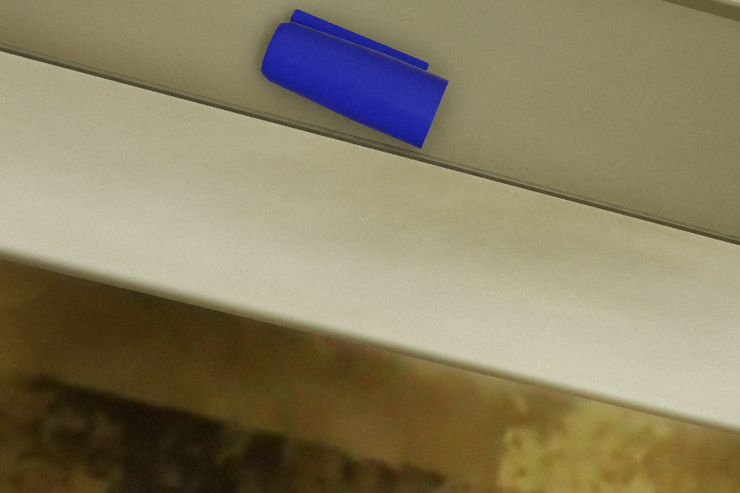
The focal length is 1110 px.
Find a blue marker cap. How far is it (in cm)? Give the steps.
Location: (302, 56)
Endpoints: (269, 41), (436, 110)
Apparent span = √((436 - 269)² + (110 - 41)²) = 181 px
Physical span ≈ 3.6 cm
Distance from the camera = focal length · physical span / apparent span = 1110 · 3.6 / 181 = 22.1 cm
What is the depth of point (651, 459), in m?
1.030
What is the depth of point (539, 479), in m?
1.006
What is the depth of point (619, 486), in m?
1.017
